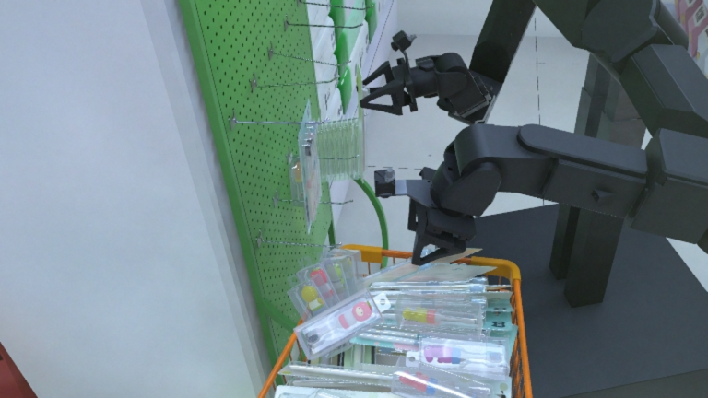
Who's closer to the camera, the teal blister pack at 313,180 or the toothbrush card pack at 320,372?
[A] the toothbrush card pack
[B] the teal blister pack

A

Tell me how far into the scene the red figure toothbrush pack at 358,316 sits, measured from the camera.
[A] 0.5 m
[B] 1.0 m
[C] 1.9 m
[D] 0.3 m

B

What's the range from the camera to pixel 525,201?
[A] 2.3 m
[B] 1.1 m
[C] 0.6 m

A

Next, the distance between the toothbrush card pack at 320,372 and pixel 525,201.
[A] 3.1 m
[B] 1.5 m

B

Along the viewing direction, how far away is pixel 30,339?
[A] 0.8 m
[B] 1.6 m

B

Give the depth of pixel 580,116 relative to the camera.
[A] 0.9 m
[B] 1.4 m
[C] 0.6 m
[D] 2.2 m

B

